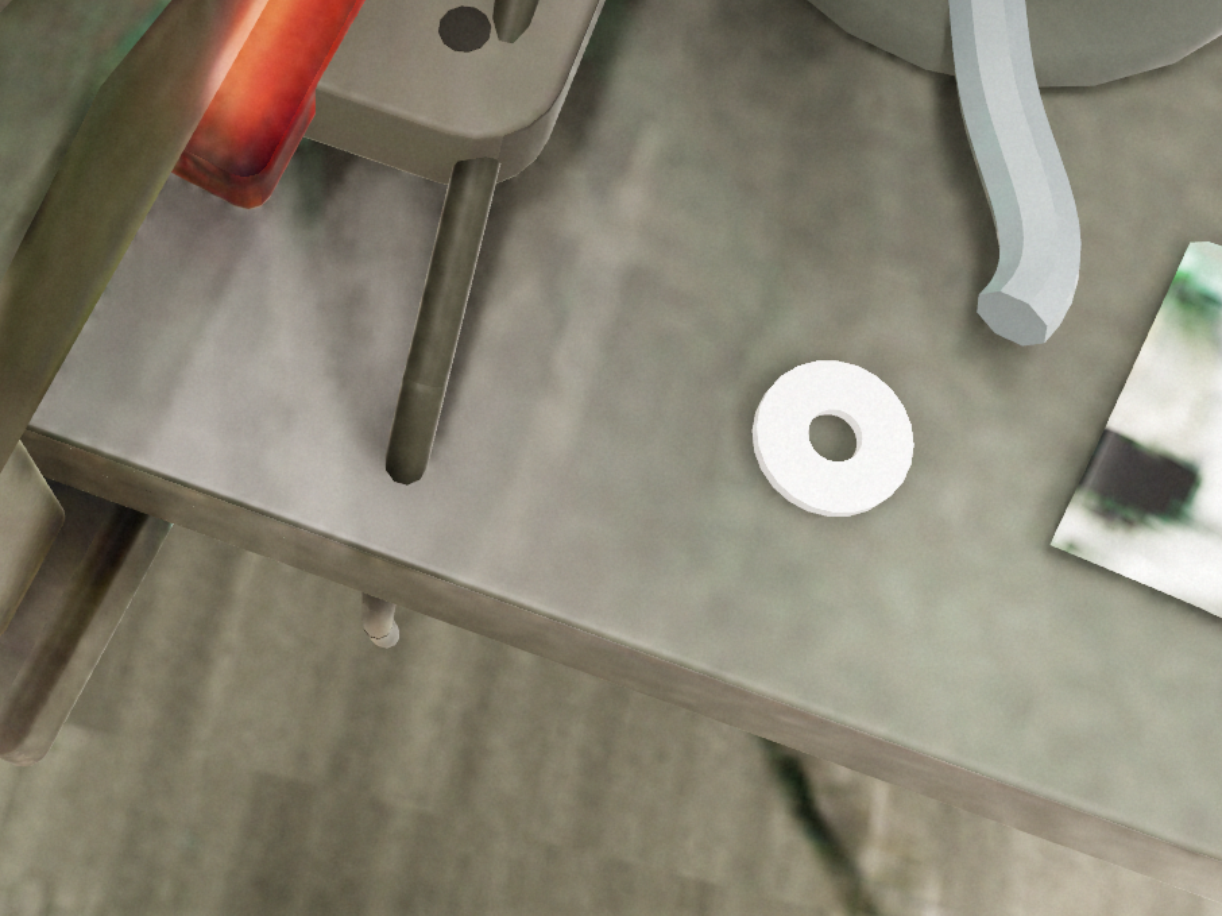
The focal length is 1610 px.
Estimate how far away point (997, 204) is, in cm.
18.4
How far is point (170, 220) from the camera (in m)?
0.197
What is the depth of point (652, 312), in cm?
19.8
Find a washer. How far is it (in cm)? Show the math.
Position in the image: (888, 422)
Edges: (776, 381), (890, 495)
Size in pixels = √((890 - 776)² + (495 - 381)²) = 161 px
Physical size ≈ 1.9 cm
Depth = focal length · physical size / size in pixels = 1610 · 1.9 / 161 = 19.0 cm
